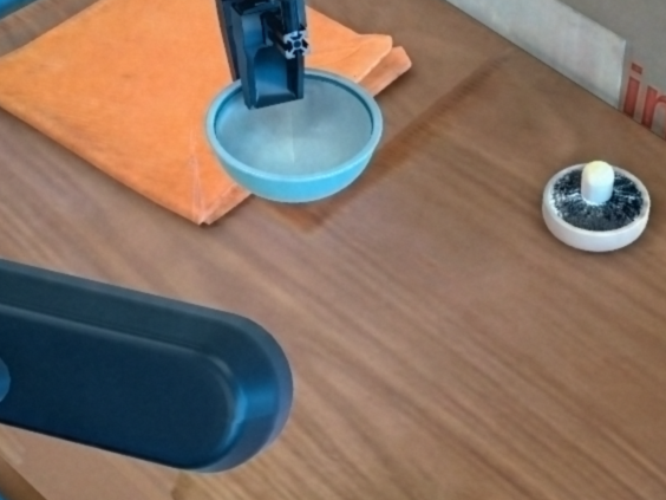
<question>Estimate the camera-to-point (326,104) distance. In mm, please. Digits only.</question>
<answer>863</answer>
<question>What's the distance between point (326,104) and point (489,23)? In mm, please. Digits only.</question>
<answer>164</answer>
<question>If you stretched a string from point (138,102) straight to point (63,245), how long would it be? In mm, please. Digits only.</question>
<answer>90</answer>
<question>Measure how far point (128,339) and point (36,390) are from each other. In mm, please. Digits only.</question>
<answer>20</answer>
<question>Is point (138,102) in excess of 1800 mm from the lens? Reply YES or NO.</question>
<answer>NO</answer>
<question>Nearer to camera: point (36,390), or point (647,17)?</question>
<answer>point (36,390)</answer>
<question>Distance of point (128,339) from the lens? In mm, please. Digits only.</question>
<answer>373</answer>
